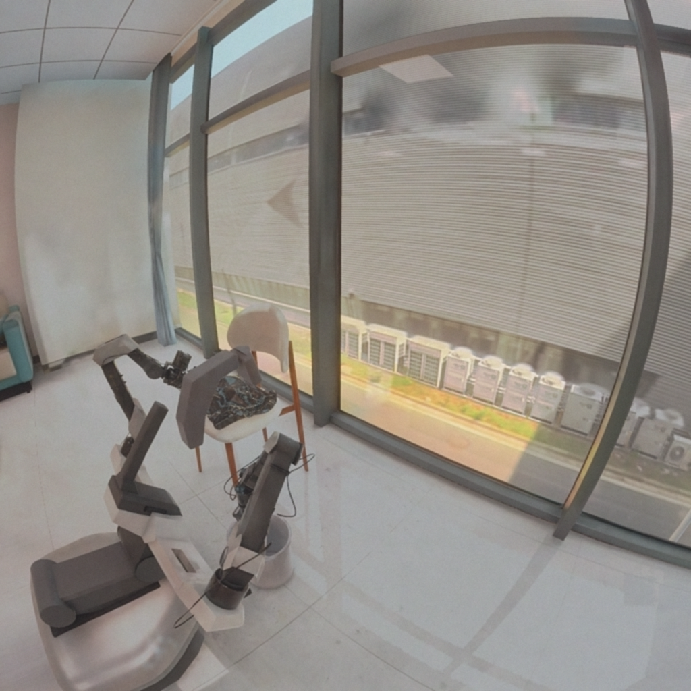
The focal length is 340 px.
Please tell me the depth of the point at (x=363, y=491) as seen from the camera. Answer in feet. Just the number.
5
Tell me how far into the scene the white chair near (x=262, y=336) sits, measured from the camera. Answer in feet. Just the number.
5
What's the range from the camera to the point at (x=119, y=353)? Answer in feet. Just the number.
3
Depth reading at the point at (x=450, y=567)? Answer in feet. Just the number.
4
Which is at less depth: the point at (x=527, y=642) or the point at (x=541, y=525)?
point at (x=527, y=642)
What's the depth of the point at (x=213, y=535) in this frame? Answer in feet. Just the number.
4
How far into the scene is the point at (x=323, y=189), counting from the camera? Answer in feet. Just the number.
5
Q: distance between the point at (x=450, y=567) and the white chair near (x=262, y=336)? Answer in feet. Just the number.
4
